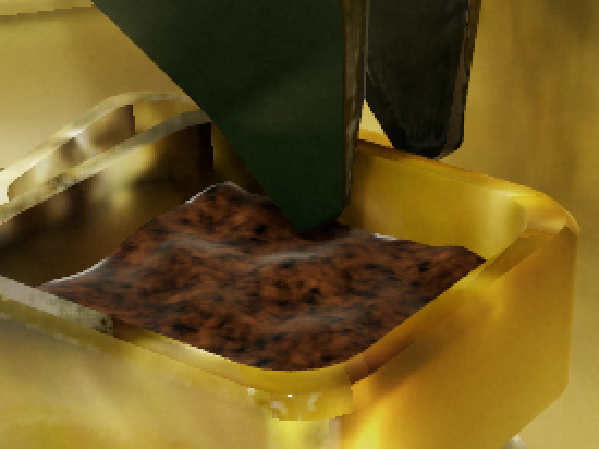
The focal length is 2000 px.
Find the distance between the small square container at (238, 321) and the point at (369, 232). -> 43mm
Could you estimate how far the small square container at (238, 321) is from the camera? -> 348mm
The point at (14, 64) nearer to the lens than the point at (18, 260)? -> no
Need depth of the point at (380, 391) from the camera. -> 311mm
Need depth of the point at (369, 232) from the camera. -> 380mm
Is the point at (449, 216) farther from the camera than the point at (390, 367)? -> yes
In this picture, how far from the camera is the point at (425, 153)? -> 403mm
